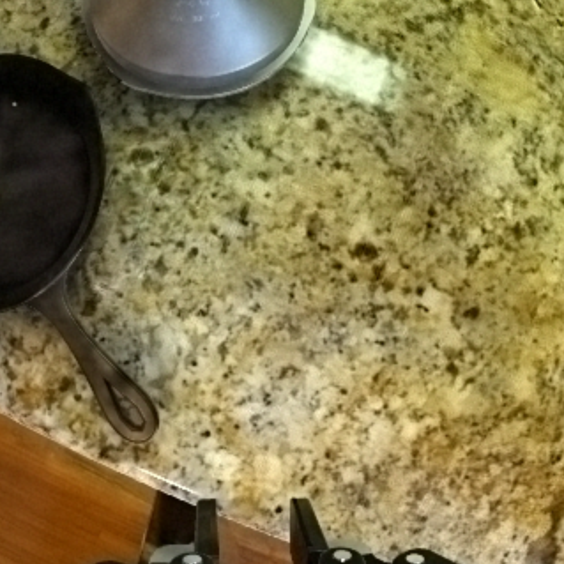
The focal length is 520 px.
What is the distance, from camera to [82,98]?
26.7cm

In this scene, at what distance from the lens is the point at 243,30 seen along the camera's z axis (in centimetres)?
25.0

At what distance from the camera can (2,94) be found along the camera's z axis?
283 mm

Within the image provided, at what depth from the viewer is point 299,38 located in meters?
0.28

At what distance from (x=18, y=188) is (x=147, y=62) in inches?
4.39

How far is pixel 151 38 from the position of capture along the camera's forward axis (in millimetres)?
245

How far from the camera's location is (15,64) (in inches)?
10.33

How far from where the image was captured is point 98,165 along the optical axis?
10.49 inches

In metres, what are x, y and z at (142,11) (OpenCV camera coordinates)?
(-0.068, -0.141, 0.237)

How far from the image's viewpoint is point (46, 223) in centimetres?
28.5

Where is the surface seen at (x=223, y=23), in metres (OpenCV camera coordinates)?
(-0.026, -0.133, 0.243)

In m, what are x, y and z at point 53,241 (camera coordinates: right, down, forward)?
(-0.134, -0.025, 0.285)

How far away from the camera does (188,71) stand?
257 millimetres
